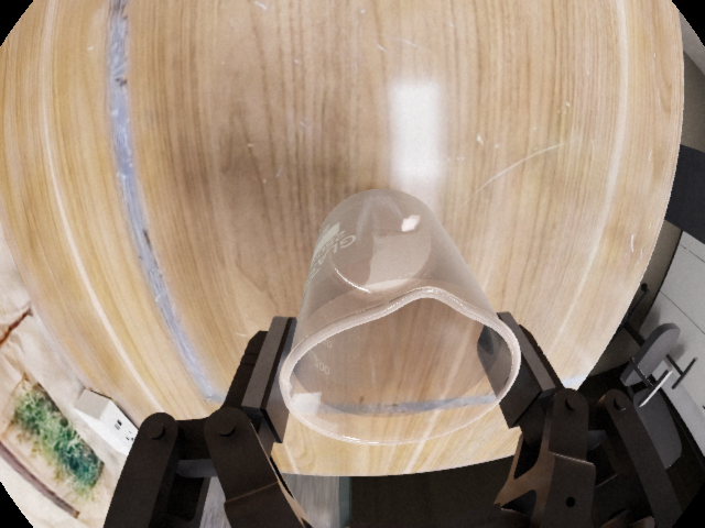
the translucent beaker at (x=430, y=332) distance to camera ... 13.3 cm
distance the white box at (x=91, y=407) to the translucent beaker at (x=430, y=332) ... 47.3 cm
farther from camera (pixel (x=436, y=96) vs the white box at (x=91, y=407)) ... The white box at (x=91, y=407)
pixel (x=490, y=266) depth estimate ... 18.2 cm
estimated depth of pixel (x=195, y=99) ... 12.7 cm
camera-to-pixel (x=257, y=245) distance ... 17.3 cm
